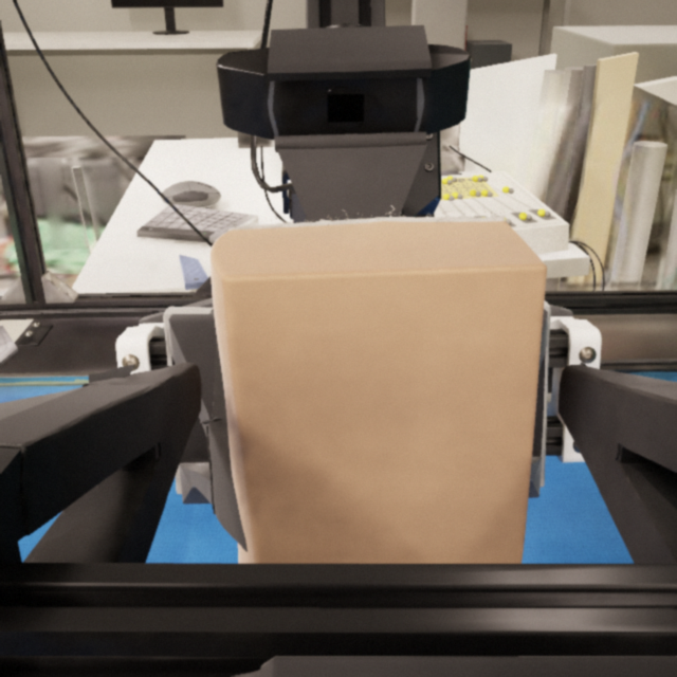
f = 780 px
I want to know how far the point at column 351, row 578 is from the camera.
about 0.080m

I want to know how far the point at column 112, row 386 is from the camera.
about 0.127m

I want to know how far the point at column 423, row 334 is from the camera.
about 0.139m

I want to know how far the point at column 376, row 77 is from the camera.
about 0.265m

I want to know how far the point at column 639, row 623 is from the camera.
about 0.075m

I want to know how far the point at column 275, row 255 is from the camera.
about 0.146m

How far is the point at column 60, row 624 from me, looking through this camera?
about 0.074m

